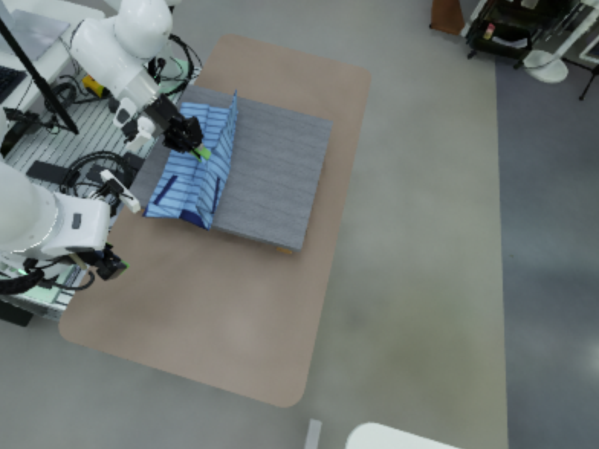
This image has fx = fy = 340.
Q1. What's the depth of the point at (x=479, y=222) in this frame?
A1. Around 219.8 cm

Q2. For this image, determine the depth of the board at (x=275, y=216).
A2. Around 87.0 cm

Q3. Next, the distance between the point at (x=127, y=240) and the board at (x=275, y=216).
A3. Around 40.1 cm

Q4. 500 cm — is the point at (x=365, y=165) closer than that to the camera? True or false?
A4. True

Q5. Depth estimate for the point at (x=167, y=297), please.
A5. Around 82.0 cm

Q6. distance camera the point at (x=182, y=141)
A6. Around 80.9 cm

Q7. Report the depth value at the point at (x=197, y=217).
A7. Around 82.9 cm

